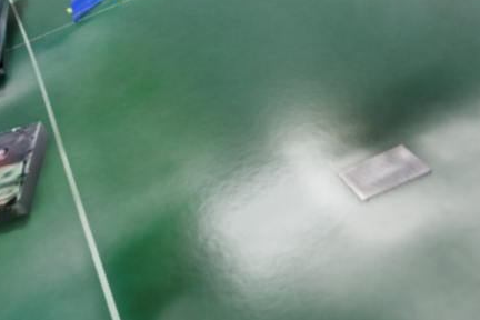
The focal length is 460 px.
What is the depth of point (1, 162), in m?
0.563
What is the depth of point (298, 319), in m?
0.364
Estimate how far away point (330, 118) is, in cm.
53.5
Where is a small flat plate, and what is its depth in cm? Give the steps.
Pixel: (368, 171)
Edge pixels: (349, 187), (416, 157)
Size in pixels = sqrt((416 - 349)^2 + (187 - 157)^2) = 73 px
Physical size: about 7.5 cm
Depth = focal length * physical size / size in pixels = 460 * 7.5 / 73 = 47.3 cm
